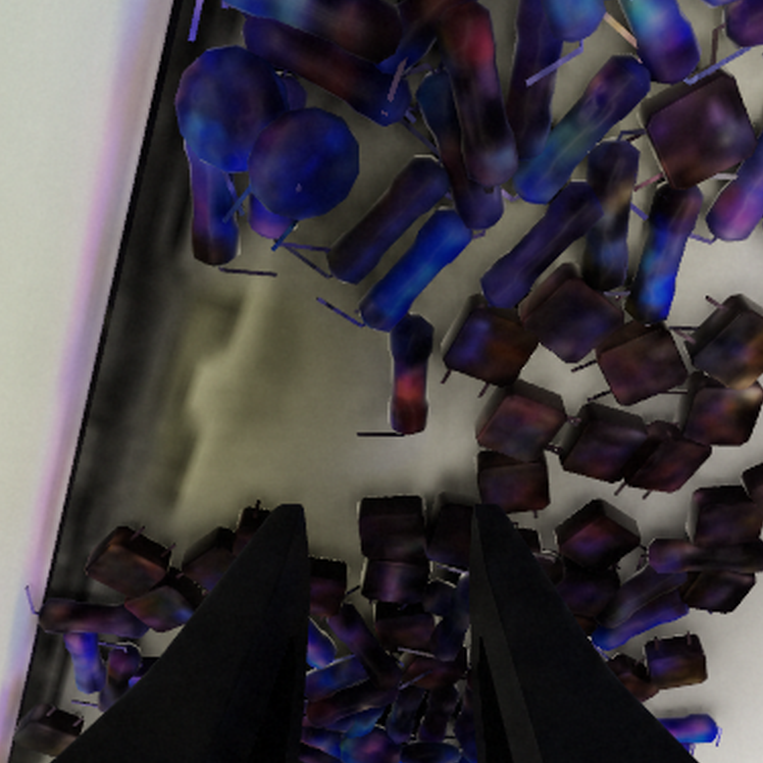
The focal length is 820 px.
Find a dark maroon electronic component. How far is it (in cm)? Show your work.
Pixel: (539, 415)
Edges: (483, 405), (556, 434)
Apparent span = √((556 − 483)² + (434 − 405)²) = 79 px
True span ≈ 1.0 cm
Depth = focal length × true span / apparent span = 820 × 1.0 / 79 = 10.4 cm
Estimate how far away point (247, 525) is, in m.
0.120
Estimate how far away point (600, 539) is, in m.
0.122
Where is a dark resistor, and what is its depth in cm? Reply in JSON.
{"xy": [413, 372], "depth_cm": 10.2}
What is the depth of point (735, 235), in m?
0.091
